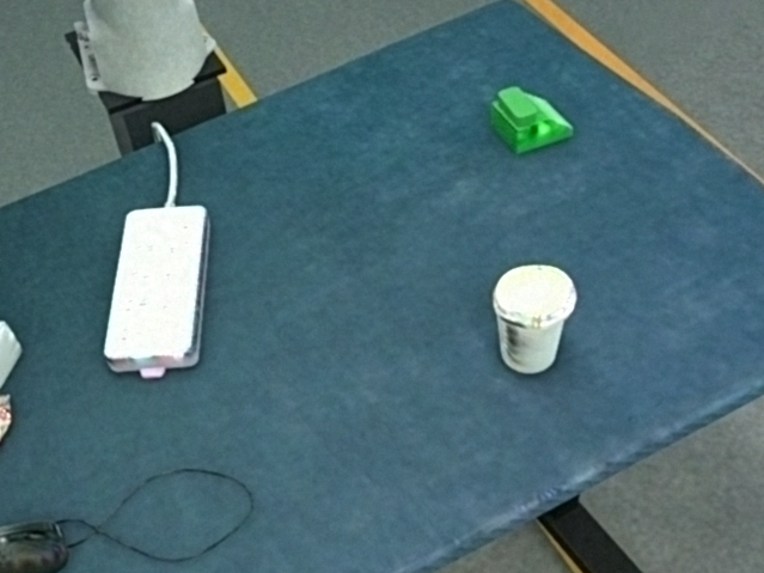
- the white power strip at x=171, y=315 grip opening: 10 centimetres
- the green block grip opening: 8 centimetres
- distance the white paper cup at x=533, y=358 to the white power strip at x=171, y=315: 39 centimetres
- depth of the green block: 133 centimetres
